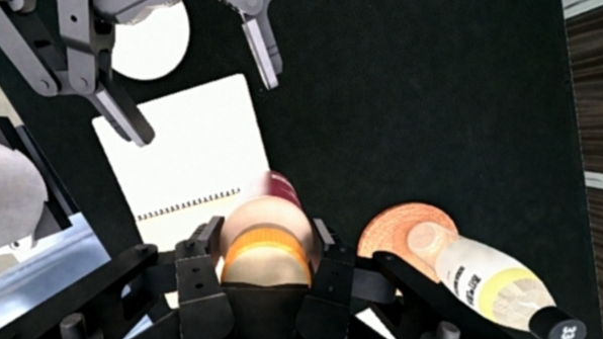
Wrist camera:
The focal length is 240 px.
| the clear bottle located at (454, 254) depth value (cm) | 28.9 |
| farther target (the spot at pixel (300, 196), the spot at pixel (532, 277)) | spot at pixel (300, 196) |
| distant one of the spot at pixel (161, 260), the spot at pixel (300, 48) | spot at pixel (300, 48) |
| nearest to cam (the spot at pixel (97, 96)|the spot at pixel (542, 70)) | spot at pixel (97, 96) |
| spatial distance the clear bottle located at (454, 254) to the spot at pixel (94, 334) (cm) | 32.9 |
| depth reading for the spot at pixel (94, 334) (cm) | 5.9 |
